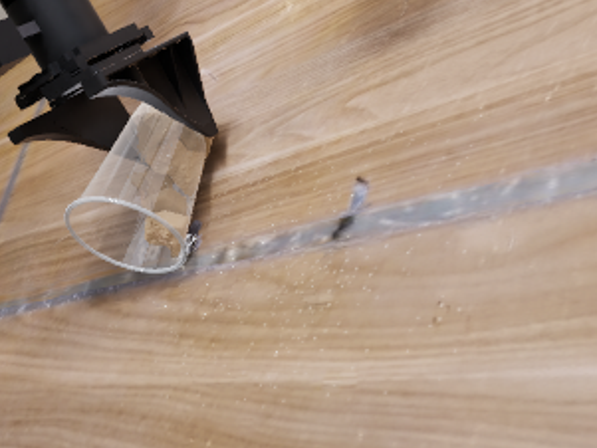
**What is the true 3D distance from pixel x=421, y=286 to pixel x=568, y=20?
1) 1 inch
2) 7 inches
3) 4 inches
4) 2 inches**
2) 7 inches

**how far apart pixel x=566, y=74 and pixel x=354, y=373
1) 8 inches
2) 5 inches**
1) 8 inches

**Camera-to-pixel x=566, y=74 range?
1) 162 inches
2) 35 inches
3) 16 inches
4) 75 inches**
3) 16 inches

